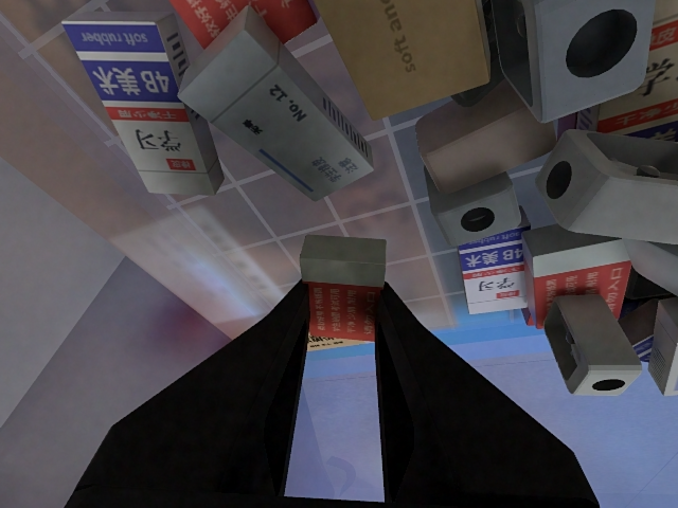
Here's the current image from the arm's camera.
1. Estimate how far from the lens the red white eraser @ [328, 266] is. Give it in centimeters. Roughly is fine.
10 centimeters
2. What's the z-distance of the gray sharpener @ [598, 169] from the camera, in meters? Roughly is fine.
0.06 meters
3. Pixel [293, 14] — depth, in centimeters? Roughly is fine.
7 centimeters
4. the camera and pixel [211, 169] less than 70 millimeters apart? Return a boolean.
false
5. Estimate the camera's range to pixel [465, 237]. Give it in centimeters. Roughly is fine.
9 centimeters
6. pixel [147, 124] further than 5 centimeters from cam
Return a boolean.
true
